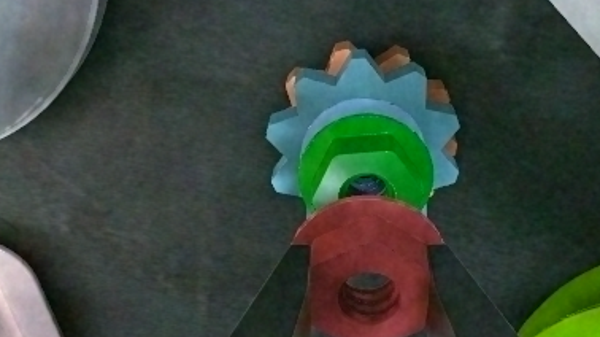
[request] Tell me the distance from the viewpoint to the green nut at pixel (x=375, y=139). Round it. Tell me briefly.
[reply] Maybe 16 centimetres.
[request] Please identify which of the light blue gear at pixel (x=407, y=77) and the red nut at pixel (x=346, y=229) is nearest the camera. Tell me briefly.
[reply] The red nut is closer.
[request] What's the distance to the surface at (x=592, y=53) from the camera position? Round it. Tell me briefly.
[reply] Somewhere near 18 centimetres.
